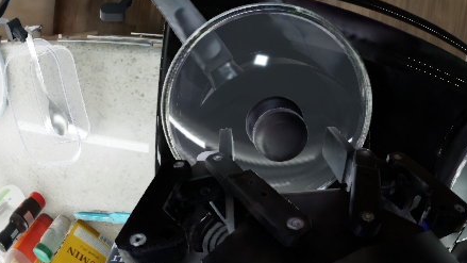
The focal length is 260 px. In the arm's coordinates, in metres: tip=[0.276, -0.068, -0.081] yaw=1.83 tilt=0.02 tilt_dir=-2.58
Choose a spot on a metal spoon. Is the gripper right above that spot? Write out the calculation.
Metal spoon: pixel (56, 114)
Going straight down, the gripper lands at: (276, 136)
Gap right in the picture ≈ -0.329 m
Gap up in the picture ≈ -0.034 m (as if seen from straight overhead; perspective puts the point's pixel above the landing spot)
Picture right, in the arm's axes = (cos(yaw), sin(yaw)) = (cos(1.83), sin(1.83)) = (-0.256, 0.967)
Picture up, in the arm's axes = (-sin(yaw), cos(yaw)) = (-0.967, -0.256)
Move = gap right × picture right + gap up × picture up = -0.329 × (-0.256, 0.967) + (-0.034) × (-0.967, -0.256) = (0.117, -0.309) m
New position = tip + move = (0.276, -0.068) + (0.117, -0.309) = (0.393, -0.377) m
Distance to move = √(0.117² + (-0.309)²) = 0.330 m
Lined up (within 0.02 m)? 0.330 ≥ 0.02, so no
